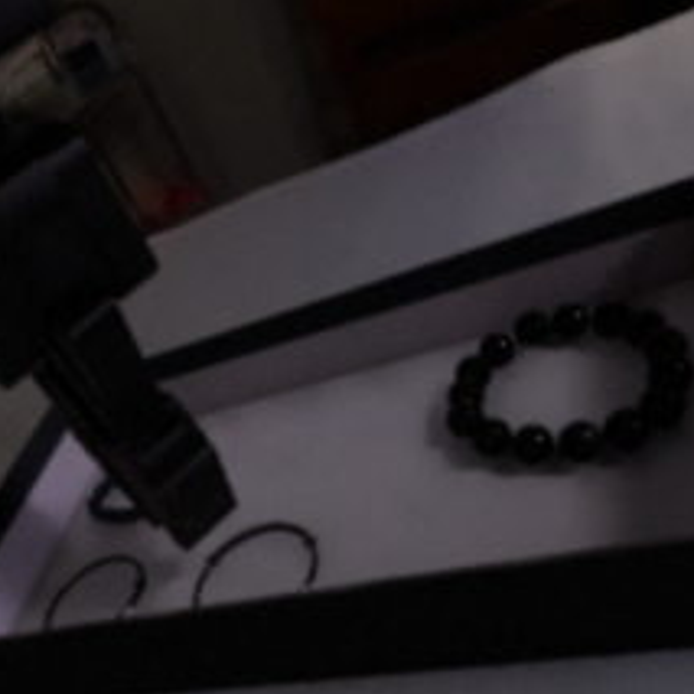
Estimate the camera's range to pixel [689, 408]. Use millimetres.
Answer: 265 mm
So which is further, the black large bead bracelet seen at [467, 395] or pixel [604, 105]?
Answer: pixel [604, 105]
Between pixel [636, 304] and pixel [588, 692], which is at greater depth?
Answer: pixel [636, 304]
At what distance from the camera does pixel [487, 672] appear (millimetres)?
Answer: 207 mm
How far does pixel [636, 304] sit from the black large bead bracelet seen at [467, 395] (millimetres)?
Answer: 82 mm
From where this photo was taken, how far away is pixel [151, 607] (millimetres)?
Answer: 284 mm
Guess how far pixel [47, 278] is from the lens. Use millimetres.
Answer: 199 mm
